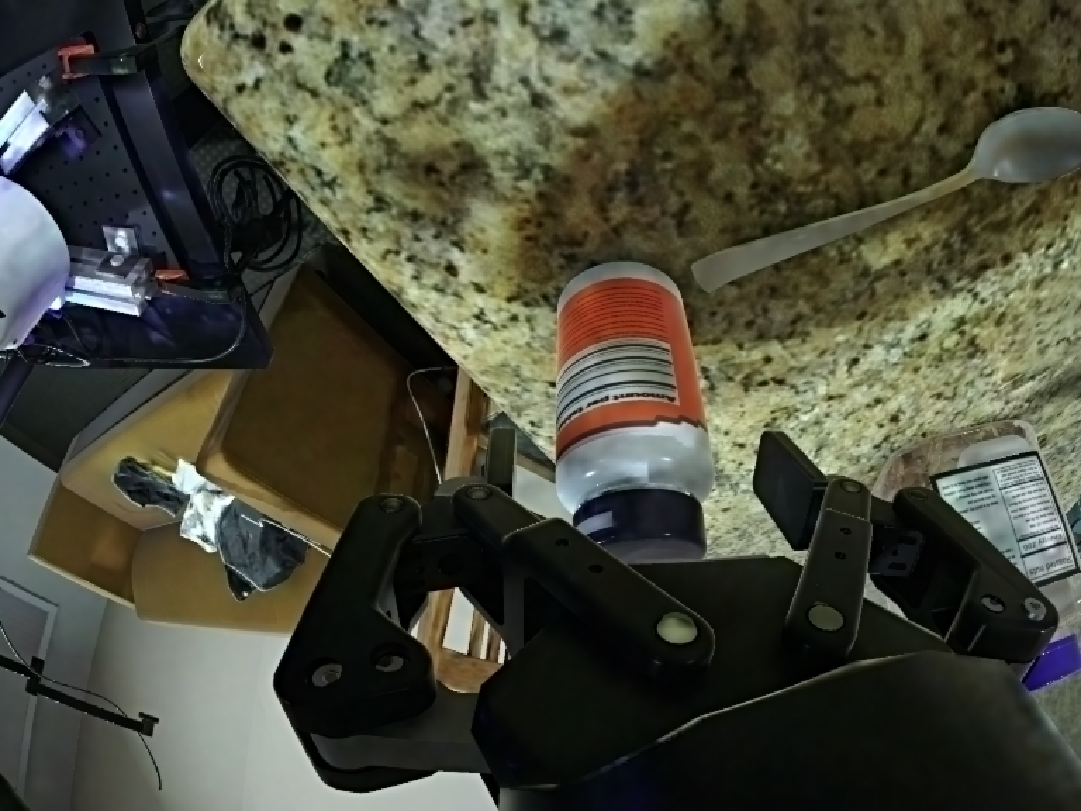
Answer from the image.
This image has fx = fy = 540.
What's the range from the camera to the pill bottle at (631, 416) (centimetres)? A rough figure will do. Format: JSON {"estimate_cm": 15}
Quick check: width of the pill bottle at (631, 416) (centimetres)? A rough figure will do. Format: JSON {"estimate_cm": 5}
